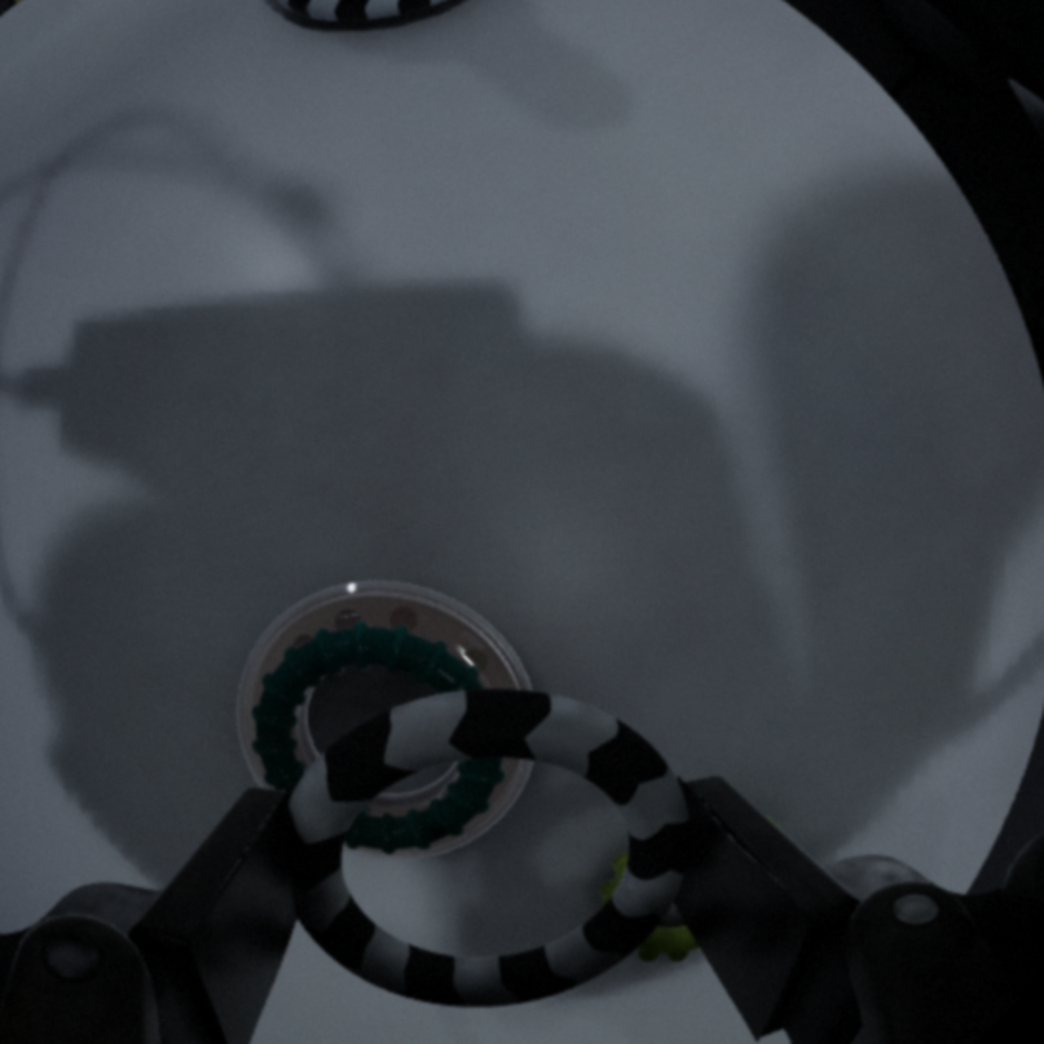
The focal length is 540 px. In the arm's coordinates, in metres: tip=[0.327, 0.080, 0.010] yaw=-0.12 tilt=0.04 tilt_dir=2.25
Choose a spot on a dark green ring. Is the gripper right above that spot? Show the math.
Dark green ring: pixel (431, 660)
Going straight down, the gripper lands at: (480, 736)
Error right in the picture ≈ -0.011 m
Error up in the picture ≈ 0.019 m
Picture right, in the arm's axes = (cos(yaw), sin(yaw)) = (cos(-0.12), sin(-0.12)) = (0.993, -0.120)
Picture up, in the arm's axes = (-sin(yaw), cos(yaw)) = (0.120, 0.993)
Move = error right × picture right + error up × picture up = -0.011 × (0.993, -0.120) + 0.019 × (0.120, 0.993) = (-0.009, 0.020) m
Goal = tip + move = (0.327, 0.080) + (-0.009, 0.020) = (0.318, 0.100) m
Length of the move = √((-0.009)² + 0.020²) = 0.022 m
Lined up (within 0.02 m)? 0.022 ≥ 0.02, so no
